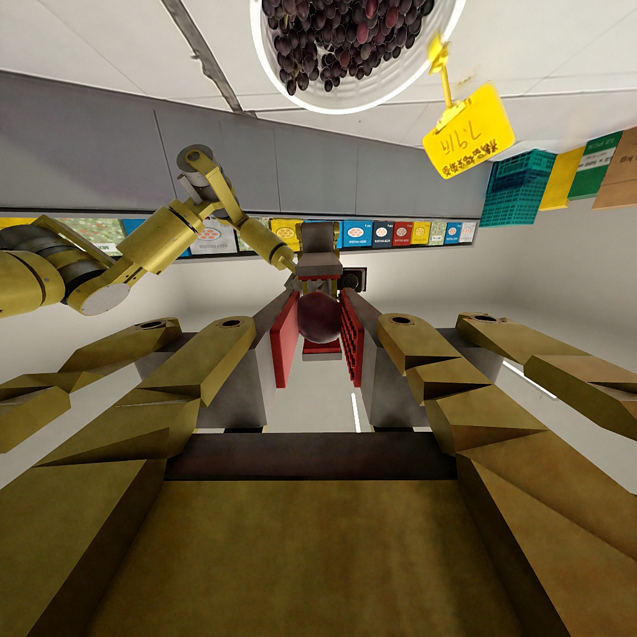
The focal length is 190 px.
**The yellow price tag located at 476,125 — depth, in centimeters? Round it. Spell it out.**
forty-six centimetres

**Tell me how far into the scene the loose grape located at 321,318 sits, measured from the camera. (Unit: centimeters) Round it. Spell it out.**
nine centimetres

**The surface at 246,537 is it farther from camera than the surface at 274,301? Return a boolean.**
false

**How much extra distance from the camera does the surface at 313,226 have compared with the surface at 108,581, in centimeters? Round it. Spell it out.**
thirteen centimetres

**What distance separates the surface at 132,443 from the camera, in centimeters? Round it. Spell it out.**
two centimetres

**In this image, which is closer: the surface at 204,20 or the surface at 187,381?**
the surface at 187,381

